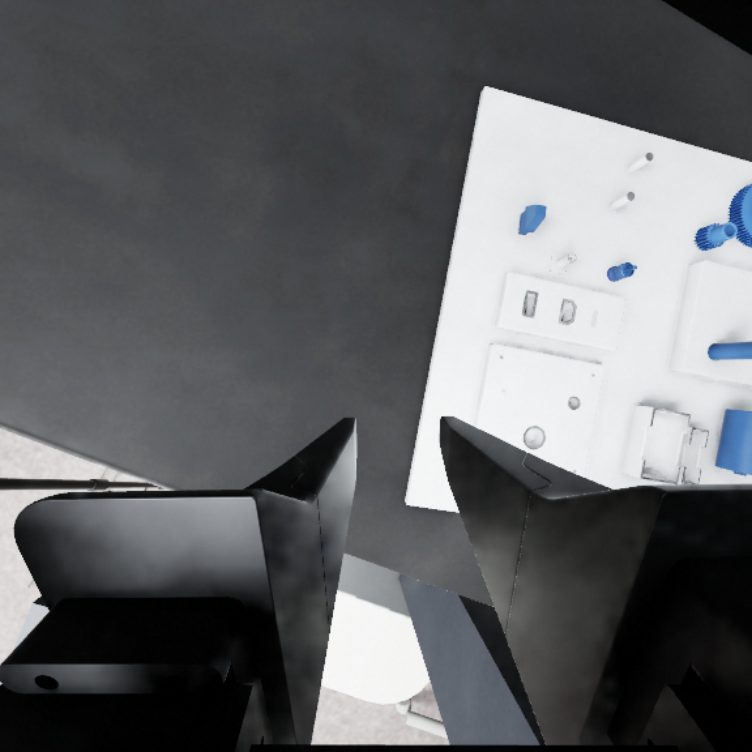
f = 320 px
Q: How far ahead of your fingertips is the blue cylinder at x=727, y=349, counting only the way the gripper faces?
A: 18.4cm
Q: what's the forward distance to the large blue cylinder at x=734, y=451 from the fingertips along the gripper's pointing direction
A: 16.6cm
Q: Up or down in my own frame, to aim at the small blue gear at x=712, y=240?
A: Up
Q: camera to the small blue gear at x=712, y=240 distance pls
A: 30.0cm
Q: Tell me whether the blue cylinder at x=727, y=349 is left or right of the end effector.
A: Right
Q: Before grasping the small blue gear at x=712, y=240, does the gripper need to go left? True or false?
A: False
Q: how far till the fingertips are even with the spot at x=445, y=550
A: 13.5cm
Q: Figure out the distance from the fingertips to the spot at x=45, y=375.
A: 31.7cm
